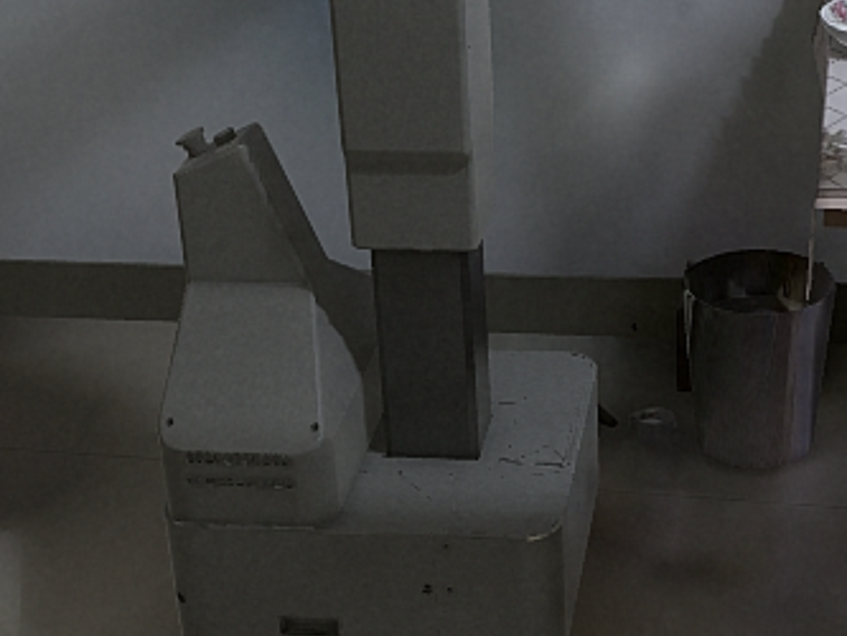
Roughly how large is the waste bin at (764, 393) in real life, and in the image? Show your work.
Physical size ≈ 34.2 cm
Edges: (759, 249), (759, 468)
Apparent size = 468 - 249 = 219 px
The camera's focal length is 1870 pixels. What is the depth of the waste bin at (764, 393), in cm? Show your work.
Depth = focal length * physical size / apparent size = 1870 * 34.2 / 219 = 292.0 cm
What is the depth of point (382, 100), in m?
2.167
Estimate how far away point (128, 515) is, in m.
2.795
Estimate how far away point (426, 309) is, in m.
2.316
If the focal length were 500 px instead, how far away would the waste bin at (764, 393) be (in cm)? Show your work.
Depth = focal length * physical size / apparent size = 500 * 34.2 / 219 = 78.1 cm
